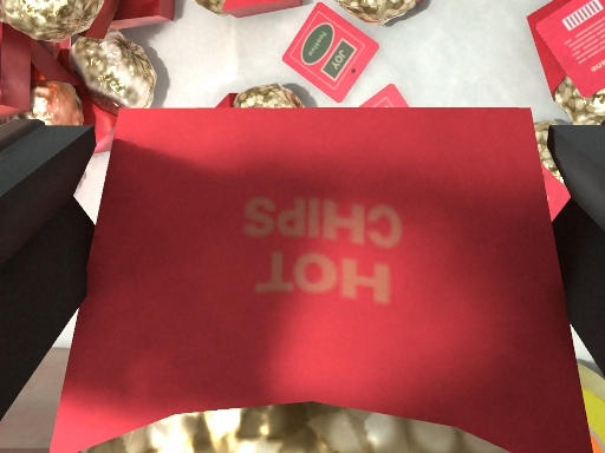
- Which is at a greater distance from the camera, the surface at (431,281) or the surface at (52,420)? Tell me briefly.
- The surface at (52,420) is deeper.
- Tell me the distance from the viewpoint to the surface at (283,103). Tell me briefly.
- It's about 47.3 cm away.
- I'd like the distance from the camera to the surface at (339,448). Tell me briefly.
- About 9.3 cm.
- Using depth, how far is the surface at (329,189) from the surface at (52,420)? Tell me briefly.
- About 36.8 cm.
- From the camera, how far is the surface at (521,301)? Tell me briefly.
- Approximately 9.0 cm.
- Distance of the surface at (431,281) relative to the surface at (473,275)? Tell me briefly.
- That's roughly 0.5 cm.
